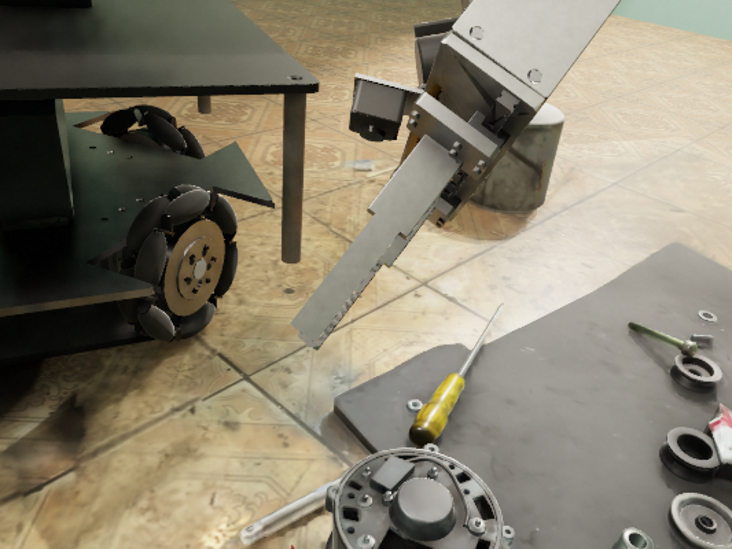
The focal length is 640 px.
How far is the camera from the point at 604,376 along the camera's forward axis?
735 millimetres

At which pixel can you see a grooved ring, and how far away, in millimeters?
[669, 457], 622 millimeters

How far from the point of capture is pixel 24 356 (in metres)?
0.69

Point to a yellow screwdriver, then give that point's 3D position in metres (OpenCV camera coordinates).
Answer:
(419,431), at (0.051, 0.148, 0.604)

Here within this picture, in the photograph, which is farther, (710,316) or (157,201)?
(710,316)

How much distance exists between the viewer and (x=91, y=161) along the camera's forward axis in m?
0.82

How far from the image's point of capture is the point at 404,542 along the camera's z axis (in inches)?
18.23

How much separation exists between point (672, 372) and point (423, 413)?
0.33 metres

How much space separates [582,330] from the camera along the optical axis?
0.81 metres

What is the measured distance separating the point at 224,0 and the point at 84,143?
0.26 metres

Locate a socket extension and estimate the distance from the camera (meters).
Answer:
(260, 531), 0.531 meters

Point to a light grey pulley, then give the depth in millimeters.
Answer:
(683, 516), 566 millimeters

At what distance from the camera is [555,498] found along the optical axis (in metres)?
0.58

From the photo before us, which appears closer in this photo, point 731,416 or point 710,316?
point 731,416

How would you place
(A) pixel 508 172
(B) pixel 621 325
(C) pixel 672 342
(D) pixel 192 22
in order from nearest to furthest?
(D) pixel 192 22 < (C) pixel 672 342 < (B) pixel 621 325 < (A) pixel 508 172

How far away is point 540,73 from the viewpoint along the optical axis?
22.5cm

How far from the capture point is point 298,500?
0.56 metres

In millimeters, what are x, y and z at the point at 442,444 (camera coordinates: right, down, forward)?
(75, 165, 624)

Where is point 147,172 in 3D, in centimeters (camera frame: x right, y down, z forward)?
(-26.9, -12.6, 80.7)

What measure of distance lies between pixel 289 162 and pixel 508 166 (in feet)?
1.91

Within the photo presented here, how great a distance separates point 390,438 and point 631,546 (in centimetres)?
23.1
